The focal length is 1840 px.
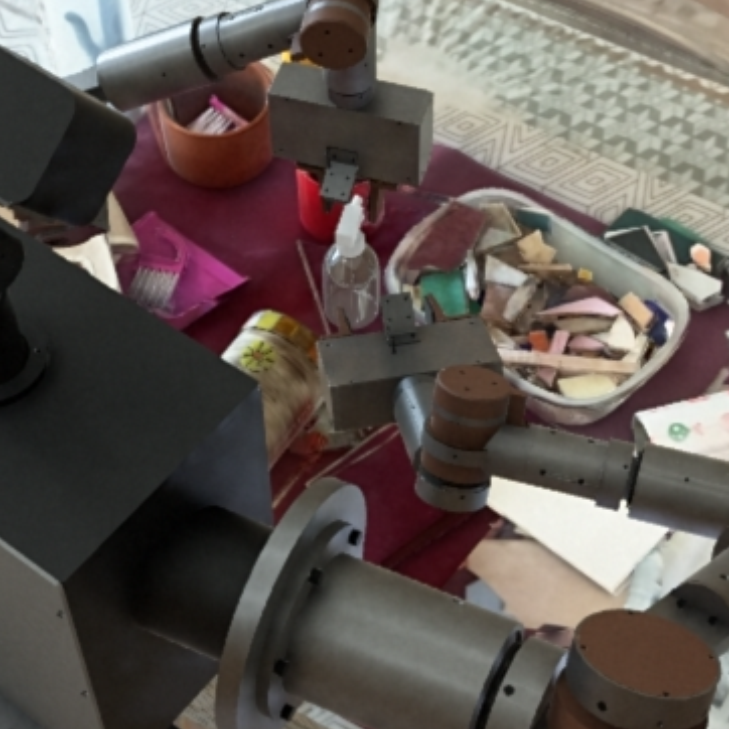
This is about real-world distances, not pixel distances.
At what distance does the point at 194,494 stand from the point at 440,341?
481 mm

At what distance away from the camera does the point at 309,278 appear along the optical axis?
1.95 meters

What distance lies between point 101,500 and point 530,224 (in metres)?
0.95

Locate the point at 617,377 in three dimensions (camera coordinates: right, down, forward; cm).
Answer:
(24.8, 1.3, 182.7)

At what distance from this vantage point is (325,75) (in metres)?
1.64

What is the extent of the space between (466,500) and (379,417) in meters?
0.17

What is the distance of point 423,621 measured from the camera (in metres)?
1.07

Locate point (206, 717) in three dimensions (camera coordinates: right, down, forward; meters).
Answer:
(-0.156, 0.350, 1.797)

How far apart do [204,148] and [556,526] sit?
0.58 metres

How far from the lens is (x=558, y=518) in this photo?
5.630ft

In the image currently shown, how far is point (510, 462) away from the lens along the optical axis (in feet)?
4.44

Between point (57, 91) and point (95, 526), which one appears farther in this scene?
point (95, 526)

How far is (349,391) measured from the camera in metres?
1.50

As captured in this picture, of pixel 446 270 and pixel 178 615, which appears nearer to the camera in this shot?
pixel 178 615

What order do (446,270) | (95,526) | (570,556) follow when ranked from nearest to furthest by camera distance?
(95,526) → (570,556) → (446,270)

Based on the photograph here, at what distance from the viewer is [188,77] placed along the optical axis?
1.58 m

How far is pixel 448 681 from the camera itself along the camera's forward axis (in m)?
1.05
